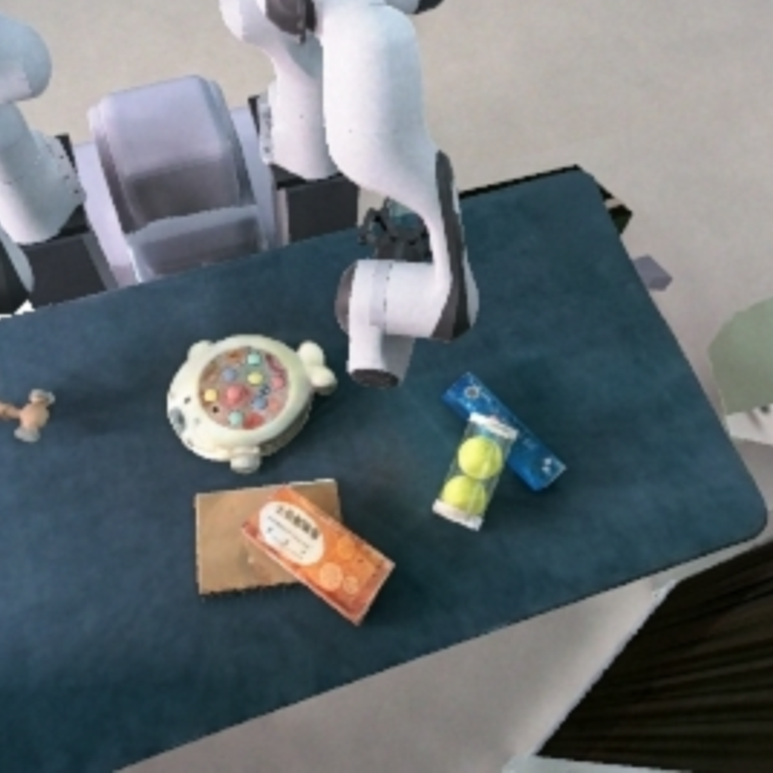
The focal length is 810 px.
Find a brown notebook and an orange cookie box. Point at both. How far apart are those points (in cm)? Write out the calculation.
Brown notebook: at (220, 546), depth: about 117.2 cm
Orange cookie box: at (359, 581), depth: about 111.6 cm
Difference across the image: about 20.4 cm
Depth difference = 117.2 - 111.6 = 5.6 cm
Straight-line distance = sqrt(difference across the image^2 + depth difference^2) = sqrt(20.4^2 + 5.6^2) = 21.2 cm
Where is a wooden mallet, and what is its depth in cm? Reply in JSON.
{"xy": [33, 419], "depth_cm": 118.8}
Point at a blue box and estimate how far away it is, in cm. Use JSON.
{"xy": [474, 399], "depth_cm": 125.5}
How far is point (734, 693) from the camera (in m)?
0.998
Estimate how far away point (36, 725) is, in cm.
106.9
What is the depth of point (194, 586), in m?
1.155
